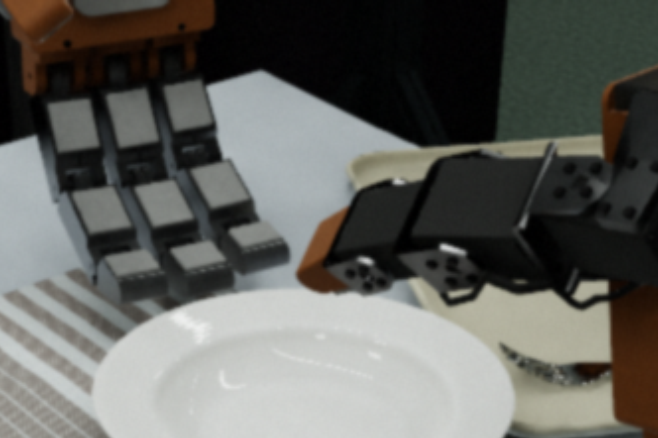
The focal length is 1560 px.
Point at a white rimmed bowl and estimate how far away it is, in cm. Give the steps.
Location: (296, 411)
Edges: (93, 386), (514, 409)
Apparent span = sqrt((514 - 93)^2 + (409 - 386)^2) = 422 px
Physical span ≈ 21.1 cm
Depth = focal length * physical span / apparent span = 1560 * 21.1 / 422 = 78.0 cm
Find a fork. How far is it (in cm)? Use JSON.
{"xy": [589, 371], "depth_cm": 86.3}
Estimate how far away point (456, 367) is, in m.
0.814
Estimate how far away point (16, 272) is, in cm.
98.5
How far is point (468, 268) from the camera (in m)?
0.517
